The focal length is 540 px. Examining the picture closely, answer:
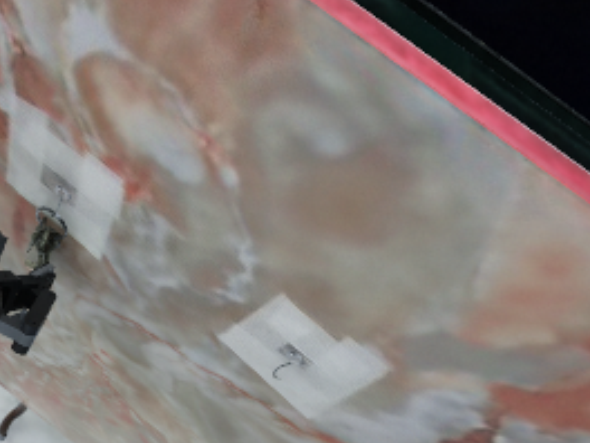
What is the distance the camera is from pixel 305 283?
35.7cm

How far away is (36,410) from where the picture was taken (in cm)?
85.2

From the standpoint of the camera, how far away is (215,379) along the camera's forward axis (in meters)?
0.480

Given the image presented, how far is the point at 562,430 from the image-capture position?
348mm

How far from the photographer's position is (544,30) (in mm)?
1189

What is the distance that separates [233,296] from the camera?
39.5 centimetres

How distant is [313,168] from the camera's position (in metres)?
0.303

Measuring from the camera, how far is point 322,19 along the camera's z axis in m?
0.257

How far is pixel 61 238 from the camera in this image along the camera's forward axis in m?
0.429
